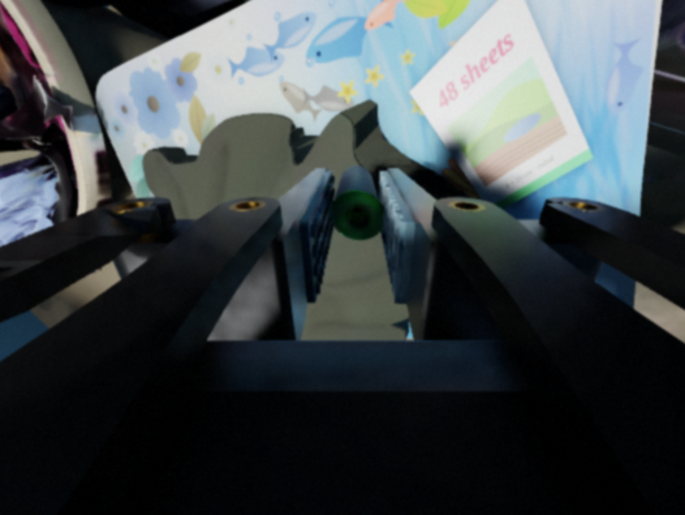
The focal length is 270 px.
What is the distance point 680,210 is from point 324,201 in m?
0.991

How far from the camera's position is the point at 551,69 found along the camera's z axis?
0.638ft

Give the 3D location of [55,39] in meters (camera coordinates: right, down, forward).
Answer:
(-0.345, -0.267, 0.328)

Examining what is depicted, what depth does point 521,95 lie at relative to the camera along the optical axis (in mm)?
208

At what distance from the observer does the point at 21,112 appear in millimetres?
353

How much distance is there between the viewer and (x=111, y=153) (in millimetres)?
411

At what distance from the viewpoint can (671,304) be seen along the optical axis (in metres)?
0.686

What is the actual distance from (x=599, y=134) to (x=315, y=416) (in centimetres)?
31.0

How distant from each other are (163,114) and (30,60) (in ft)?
0.507

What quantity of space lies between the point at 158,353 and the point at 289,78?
0.323 metres

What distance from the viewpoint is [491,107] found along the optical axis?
21.9cm

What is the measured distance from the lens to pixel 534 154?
221mm

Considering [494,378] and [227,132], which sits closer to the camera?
[494,378]

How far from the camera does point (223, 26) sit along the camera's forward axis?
274mm

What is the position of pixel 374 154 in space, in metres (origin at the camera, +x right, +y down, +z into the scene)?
(0.030, -0.094, 0.232)

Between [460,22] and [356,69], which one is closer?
[460,22]

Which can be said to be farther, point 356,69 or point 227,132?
point 227,132
